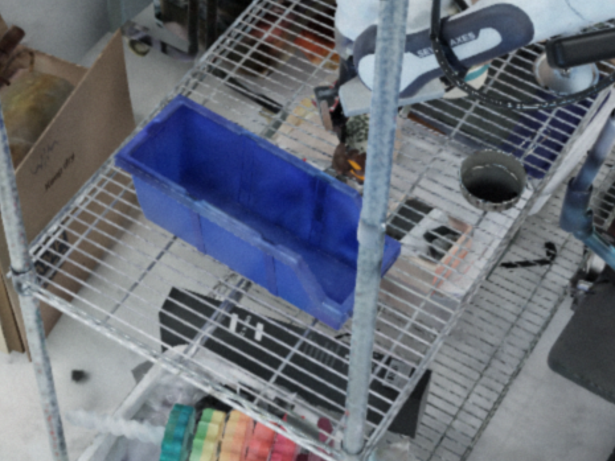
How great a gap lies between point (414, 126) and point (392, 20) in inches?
58.83

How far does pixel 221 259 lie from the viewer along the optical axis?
2.022 meters

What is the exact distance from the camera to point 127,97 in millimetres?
2832

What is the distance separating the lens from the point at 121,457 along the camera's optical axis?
243.9 centimetres

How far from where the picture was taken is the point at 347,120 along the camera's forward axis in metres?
2.103

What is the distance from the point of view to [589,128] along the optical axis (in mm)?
2884

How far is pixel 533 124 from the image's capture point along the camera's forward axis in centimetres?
271.4

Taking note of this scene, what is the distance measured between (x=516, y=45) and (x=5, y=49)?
1.307 m

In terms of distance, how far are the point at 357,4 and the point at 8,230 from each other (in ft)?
1.721

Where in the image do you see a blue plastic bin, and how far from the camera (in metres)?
[282,230], 2.066 metres

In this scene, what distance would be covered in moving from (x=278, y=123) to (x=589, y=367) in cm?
100.2

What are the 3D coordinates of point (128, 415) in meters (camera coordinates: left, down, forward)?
(0.279, 0.288, 2.415)

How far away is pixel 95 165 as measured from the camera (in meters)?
2.782

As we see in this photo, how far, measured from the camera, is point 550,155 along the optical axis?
268.0 cm

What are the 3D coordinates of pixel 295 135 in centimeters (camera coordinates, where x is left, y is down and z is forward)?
(2.0, -16.2, 259.9)
